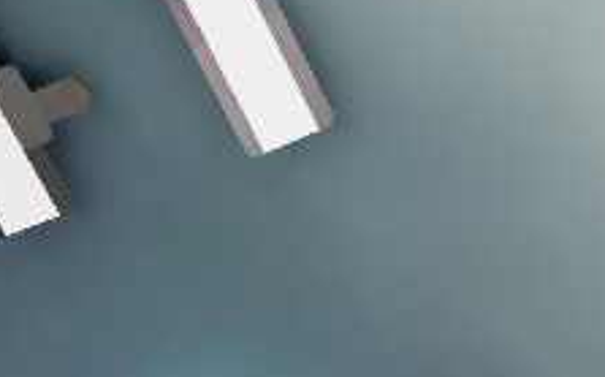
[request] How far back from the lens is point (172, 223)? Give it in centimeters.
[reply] 19.9 cm
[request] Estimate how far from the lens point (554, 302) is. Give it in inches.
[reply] 8.1 in
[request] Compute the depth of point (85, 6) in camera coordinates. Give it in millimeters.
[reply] 185 mm
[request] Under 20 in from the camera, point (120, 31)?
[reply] yes
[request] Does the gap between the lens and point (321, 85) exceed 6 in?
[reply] yes
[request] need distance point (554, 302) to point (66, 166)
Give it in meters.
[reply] 0.065 m
